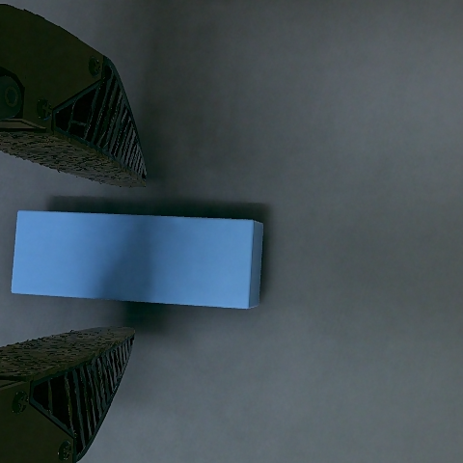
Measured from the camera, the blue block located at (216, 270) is 18.4 cm away.
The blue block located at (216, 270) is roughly 2.8 cm across.
